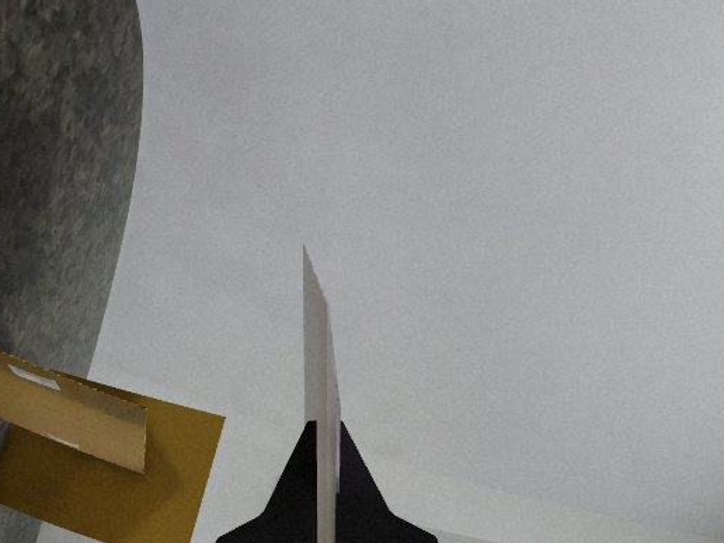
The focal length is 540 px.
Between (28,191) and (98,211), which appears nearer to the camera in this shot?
(28,191)

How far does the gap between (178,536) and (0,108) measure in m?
0.308

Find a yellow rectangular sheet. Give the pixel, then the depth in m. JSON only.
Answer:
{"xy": [62, 409], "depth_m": 0.267}

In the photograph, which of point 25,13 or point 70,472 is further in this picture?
point 70,472

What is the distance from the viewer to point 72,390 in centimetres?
23.0

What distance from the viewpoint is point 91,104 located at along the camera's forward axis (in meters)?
0.355

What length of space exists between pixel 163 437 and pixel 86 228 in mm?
207

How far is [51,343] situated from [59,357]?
0.051 meters

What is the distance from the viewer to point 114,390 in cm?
41.3

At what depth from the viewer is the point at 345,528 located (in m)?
0.063

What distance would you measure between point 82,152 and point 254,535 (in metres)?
0.392

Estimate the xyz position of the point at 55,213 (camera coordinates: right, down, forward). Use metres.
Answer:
(-0.229, -0.047, 0.363)

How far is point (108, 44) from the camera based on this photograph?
1.105 feet

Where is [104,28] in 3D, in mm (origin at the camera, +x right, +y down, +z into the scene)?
(-171, -169, 317)

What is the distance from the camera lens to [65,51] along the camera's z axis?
0.899 ft

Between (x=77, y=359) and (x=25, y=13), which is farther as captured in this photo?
(x=77, y=359)

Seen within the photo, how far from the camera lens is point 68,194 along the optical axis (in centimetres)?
37.6

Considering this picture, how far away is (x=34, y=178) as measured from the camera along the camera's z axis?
302mm
